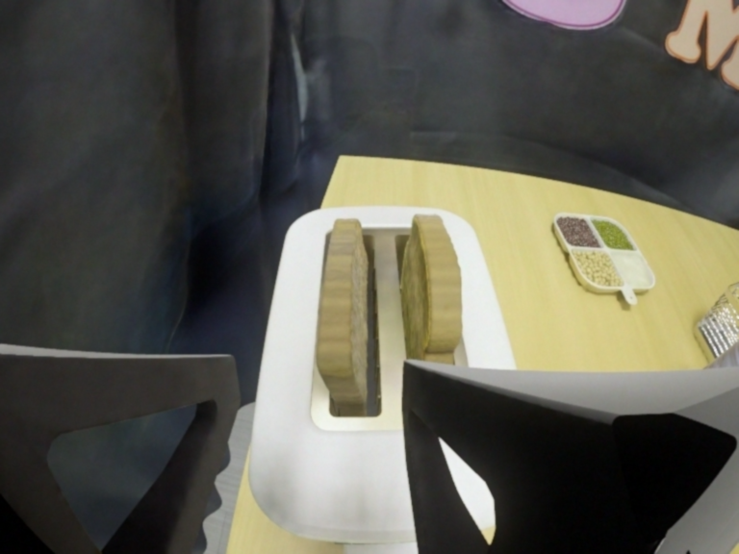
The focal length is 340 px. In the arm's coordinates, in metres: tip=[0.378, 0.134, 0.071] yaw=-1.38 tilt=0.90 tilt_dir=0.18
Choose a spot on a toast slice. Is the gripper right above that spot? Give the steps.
Toast slice: at (348, 279)
Going straight down, the gripper lands at: (337, 447)
Offset right in the picture ≈ 0.003 m
Offset up in the picture ≈ 0.070 m
Picture right, in the arm's axes = (cos(yaw), sin(yaw)) = (cos(-1.38), sin(-1.38)) = (0.190, -0.982)
Picture up, in the arm's axes = (-sin(yaw), cos(yaw)) = (0.982, 0.190)
Move = offset right · picture right + offset up · picture up = 0.003 · (0.190, -0.982) + 0.070 · (0.982, 0.190) = (0.069, 0.010) m
New position = tip + move = (0.378, 0.134) + (0.069, 0.010) = (0.447, 0.144) m
Length of the move = √(0.069² + 0.010²) = 0.070 m
Lined up (within 0.02 m)? 0.070 ≥ 0.02, so no
